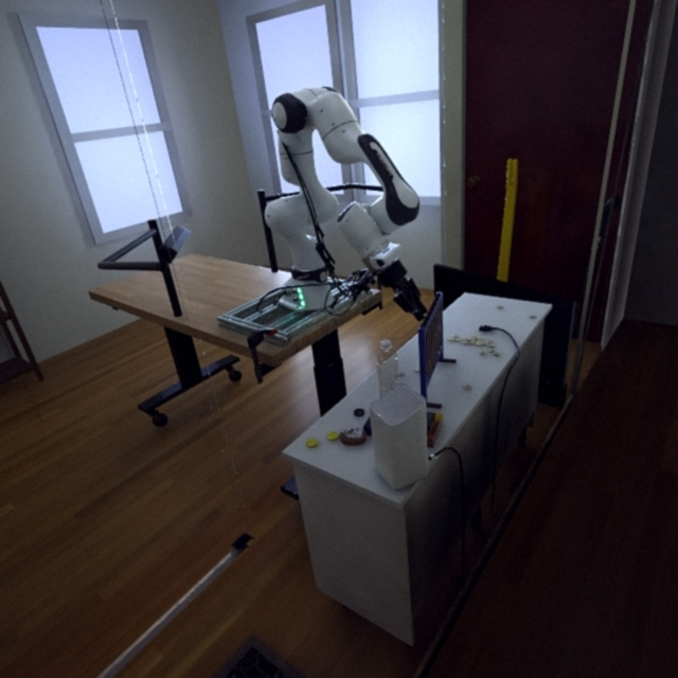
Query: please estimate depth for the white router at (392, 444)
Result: Approximately 103cm
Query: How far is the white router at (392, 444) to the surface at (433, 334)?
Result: Approximately 50cm
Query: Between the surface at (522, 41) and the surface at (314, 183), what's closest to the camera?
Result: The surface at (314, 183)
